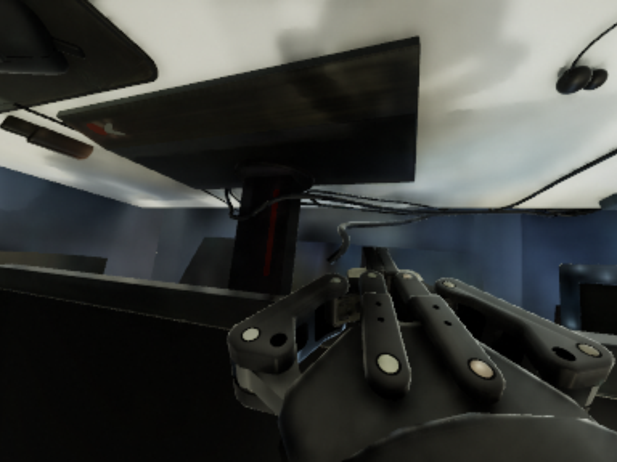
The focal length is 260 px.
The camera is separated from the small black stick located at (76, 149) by 300 millimetres.
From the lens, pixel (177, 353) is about 200 millimetres away.
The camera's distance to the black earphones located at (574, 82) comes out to 130 millimetres.
